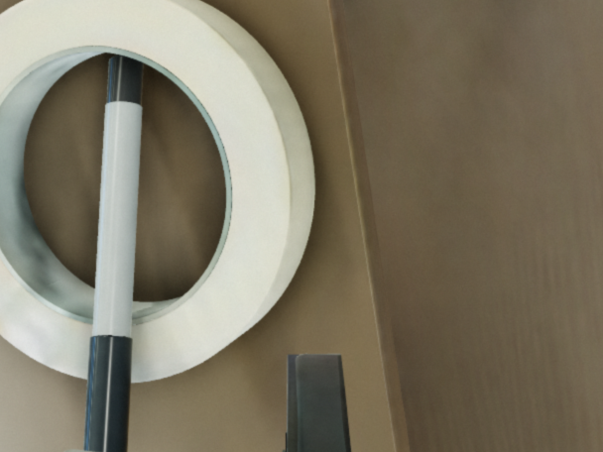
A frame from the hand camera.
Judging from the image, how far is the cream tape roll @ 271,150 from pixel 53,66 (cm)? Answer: 7.3
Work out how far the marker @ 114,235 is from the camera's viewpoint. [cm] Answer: 33.9
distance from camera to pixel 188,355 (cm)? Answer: 34.1
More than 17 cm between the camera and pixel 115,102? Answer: yes
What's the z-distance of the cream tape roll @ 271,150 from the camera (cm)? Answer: 32.4
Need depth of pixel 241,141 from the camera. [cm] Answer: 32.6
